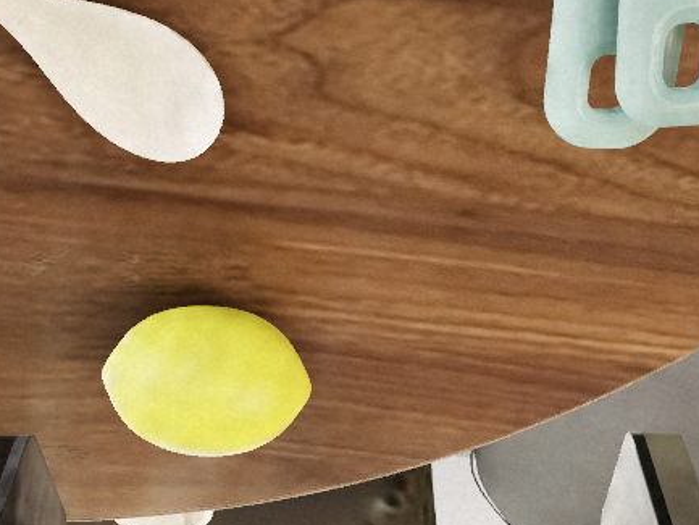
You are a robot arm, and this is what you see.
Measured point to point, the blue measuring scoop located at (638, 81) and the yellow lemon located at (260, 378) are 15.1 cm apart.
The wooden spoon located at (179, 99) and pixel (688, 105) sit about 13.4 cm from each other.
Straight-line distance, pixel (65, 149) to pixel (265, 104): 5.9 cm.
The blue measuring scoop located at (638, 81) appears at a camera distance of 13.6 cm.
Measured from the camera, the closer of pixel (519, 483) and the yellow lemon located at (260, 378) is the yellow lemon located at (260, 378).
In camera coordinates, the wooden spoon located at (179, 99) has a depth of 22.6 cm.
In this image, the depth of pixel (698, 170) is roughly 23.9 cm.
